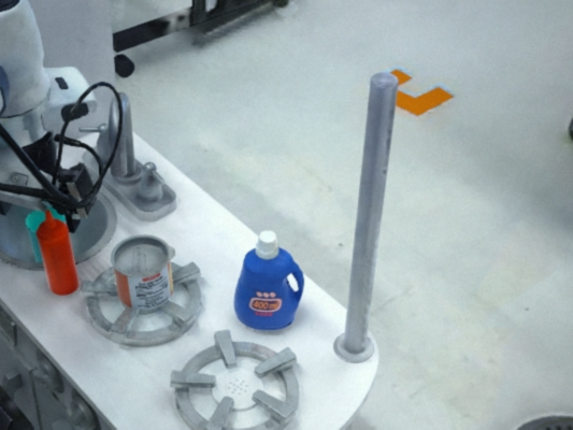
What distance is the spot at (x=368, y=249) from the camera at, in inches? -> 42.0 inches.
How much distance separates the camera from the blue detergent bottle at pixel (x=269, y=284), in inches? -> 45.0 inches.
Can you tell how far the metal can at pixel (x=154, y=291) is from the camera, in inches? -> 45.7 inches.
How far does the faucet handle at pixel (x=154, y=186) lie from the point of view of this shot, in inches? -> 51.8 inches.
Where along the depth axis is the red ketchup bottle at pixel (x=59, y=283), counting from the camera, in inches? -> 47.6 inches.
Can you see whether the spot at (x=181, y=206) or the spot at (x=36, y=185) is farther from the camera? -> The spot at (x=181, y=206).
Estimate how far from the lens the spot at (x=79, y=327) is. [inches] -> 46.7 inches.
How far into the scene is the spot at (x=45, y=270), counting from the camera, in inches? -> 47.5 inches.
